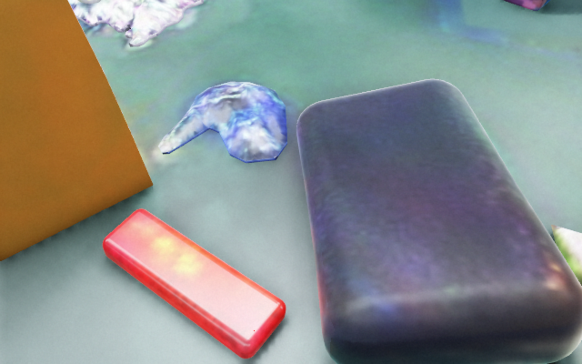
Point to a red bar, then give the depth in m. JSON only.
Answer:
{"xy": [195, 285], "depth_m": 0.199}

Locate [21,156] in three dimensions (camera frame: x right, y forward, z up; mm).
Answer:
(-102, 197, 10)

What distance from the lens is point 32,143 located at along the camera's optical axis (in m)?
0.196

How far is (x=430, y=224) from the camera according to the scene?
6.82 inches

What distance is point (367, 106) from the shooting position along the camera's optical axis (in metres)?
0.231

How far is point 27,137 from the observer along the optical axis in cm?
19.4

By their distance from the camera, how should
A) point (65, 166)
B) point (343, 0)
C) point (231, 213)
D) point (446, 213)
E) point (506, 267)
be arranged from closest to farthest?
1. point (506, 267)
2. point (446, 213)
3. point (65, 166)
4. point (231, 213)
5. point (343, 0)

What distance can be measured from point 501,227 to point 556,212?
0.064m

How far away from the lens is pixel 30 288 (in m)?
0.215

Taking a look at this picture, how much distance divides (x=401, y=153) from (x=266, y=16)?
0.165 m

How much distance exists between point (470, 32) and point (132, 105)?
0.641ft

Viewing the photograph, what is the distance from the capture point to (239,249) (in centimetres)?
21.9

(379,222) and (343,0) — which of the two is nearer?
(379,222)

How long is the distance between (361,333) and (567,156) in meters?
0.145

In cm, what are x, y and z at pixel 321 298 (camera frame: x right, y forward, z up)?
(1.0, 17.1, -3.8)

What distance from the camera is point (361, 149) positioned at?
0.684 feet

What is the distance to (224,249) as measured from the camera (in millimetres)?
219

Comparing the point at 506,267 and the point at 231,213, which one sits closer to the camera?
the point at 506,267
